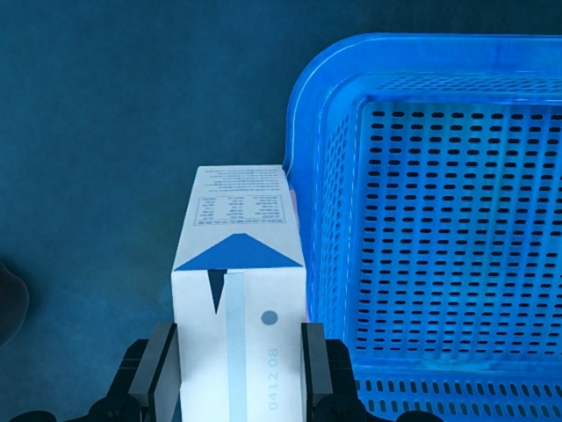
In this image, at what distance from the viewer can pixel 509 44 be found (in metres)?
0.243

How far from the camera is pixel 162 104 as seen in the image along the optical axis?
358 mm

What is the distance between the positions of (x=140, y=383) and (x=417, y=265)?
0.877 feet

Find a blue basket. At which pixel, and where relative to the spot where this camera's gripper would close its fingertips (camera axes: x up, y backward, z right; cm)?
[525,69], offset (10.5, -6.7, 11.6)

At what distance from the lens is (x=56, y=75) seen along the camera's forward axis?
353 mm

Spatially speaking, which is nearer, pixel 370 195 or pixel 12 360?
pixel 370 195

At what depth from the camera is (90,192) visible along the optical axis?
0.379 meters

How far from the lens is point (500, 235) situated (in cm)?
37.8

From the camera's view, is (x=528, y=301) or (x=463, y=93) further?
(x=528, y=301)

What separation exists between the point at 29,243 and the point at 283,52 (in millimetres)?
211

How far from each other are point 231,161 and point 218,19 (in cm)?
8.6

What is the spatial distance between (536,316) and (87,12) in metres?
0.349

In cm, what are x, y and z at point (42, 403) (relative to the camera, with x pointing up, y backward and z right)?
(-14.5, -43.8, -17.9)

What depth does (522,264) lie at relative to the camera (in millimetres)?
384

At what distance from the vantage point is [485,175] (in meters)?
0.370

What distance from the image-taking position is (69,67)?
35.1 cm

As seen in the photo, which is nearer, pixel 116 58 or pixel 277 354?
pixel 277 354

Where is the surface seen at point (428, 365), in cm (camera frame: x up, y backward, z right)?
(-10.9, -41.3, 10.4)
